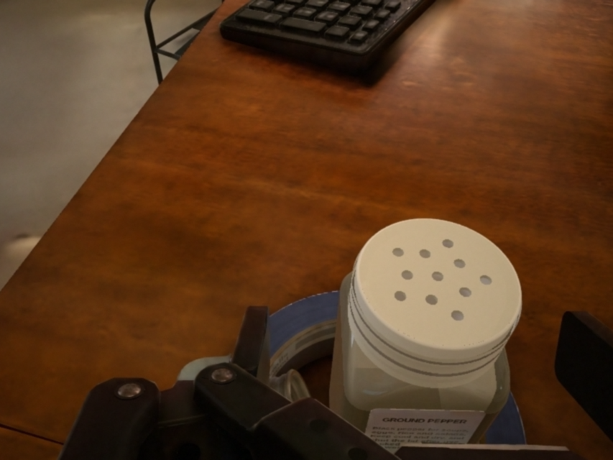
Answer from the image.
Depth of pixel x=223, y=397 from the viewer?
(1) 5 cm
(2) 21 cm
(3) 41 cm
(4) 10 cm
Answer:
(4) 10 cm
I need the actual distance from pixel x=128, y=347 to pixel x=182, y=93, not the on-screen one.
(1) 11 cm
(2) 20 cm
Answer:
(2) 20 cm
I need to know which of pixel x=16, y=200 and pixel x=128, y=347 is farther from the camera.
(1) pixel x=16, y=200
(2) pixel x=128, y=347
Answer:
(1) pixel x=16, y=200
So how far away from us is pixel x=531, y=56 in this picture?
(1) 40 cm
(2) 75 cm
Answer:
(1) 40 cm
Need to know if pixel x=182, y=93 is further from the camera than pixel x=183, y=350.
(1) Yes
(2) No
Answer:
(1) Yes
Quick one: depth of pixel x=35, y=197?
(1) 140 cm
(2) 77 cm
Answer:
(1) 140 cm
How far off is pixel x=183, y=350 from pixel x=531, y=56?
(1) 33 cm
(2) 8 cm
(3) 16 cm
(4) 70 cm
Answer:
(1) 33 cm
